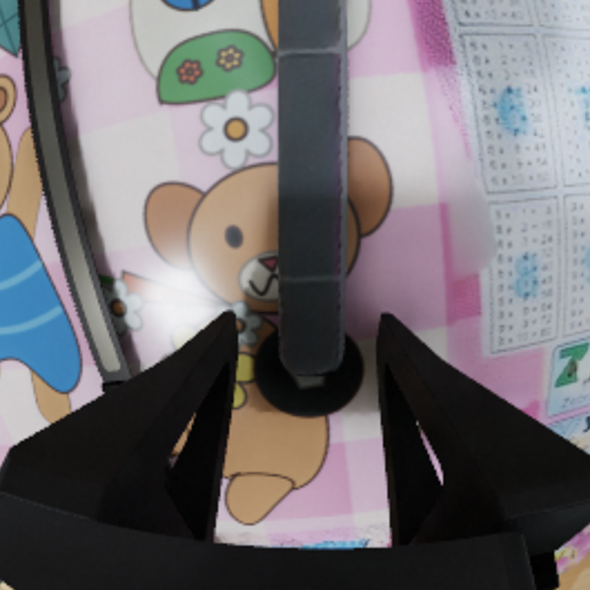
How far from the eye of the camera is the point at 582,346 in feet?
0.414

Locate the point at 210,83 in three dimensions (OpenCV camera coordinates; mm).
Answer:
(-25, -61, 107)

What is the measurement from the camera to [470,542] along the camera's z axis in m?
0.038

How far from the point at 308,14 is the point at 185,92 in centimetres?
4.2

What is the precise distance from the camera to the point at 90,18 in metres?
0.100

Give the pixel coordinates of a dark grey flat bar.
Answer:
(312,47)

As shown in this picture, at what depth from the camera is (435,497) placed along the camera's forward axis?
0.089 metres

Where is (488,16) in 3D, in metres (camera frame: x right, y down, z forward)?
(0.059, -0.083, 0.096)

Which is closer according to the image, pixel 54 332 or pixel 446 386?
pixel 446 386

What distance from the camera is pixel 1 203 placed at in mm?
120

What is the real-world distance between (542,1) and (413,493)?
15.0 cm

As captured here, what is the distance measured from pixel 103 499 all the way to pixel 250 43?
0.376ft

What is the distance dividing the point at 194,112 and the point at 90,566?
112mm

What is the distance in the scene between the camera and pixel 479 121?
0.348 feet

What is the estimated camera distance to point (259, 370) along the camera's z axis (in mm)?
133

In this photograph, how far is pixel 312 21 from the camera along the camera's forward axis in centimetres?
9.6

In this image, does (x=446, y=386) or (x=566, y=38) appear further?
(x=566, y=38)

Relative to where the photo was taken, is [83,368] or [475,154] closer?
[475,154]
